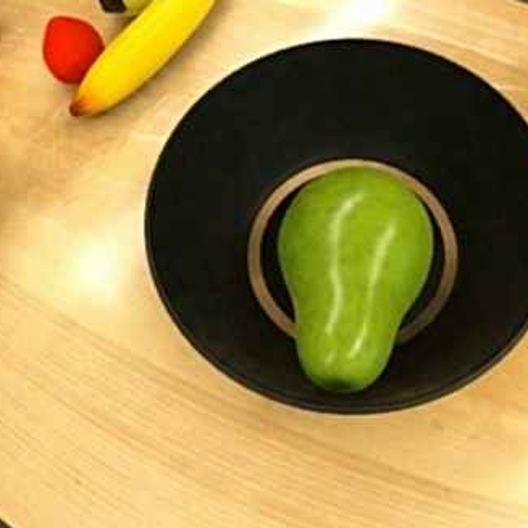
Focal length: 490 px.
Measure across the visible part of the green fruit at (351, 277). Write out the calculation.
True size ≈ 5.7 cm
Edges: (278, 243), (409, 305)
Size in the image = √((409 − 278)² + (305 − 243)²) = 145 px
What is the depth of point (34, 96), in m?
0.30
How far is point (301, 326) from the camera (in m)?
0.17
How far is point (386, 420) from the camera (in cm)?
20.7
